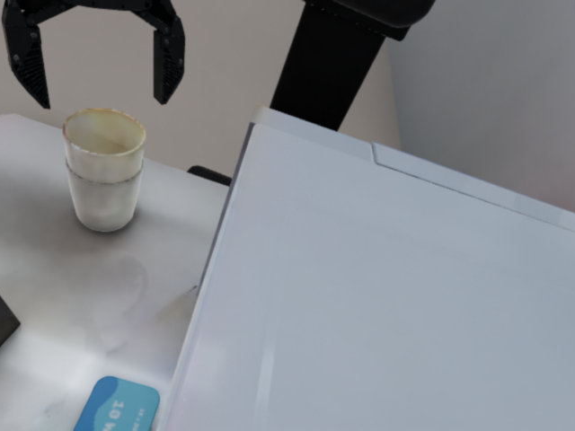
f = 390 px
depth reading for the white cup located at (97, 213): 17.5 inches
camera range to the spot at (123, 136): 17.8 inches
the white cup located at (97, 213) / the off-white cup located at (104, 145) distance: 3.3 inches
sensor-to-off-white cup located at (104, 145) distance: 18.1 inches
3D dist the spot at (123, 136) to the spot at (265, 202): 11.8 inches
